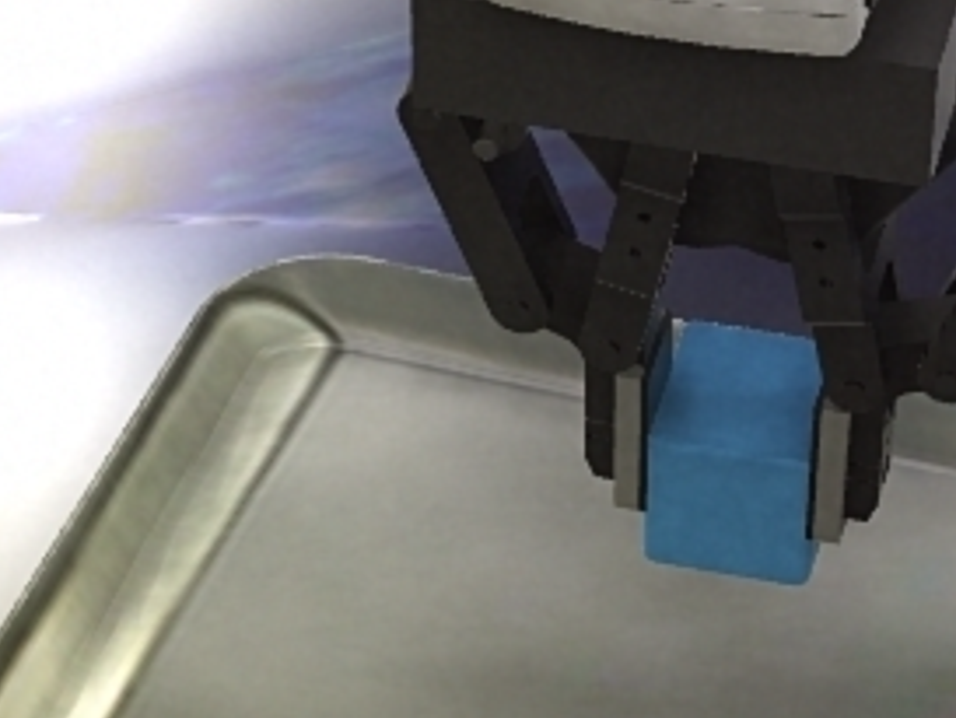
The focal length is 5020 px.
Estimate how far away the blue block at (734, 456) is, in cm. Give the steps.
Physical size ≈ 4.9 cm
Opposite edges: (729, 573), (741, 329)
Size in the image = sqrt((741 - 729)^2 + (573 - 329)^2) = 244 px
Distance from the camera = focal length * physical size / size in the image = 5020 * 4.9 / 244 = 100.8 cm
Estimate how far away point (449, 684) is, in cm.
107.5
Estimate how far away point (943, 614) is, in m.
1.091
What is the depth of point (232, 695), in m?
1.072
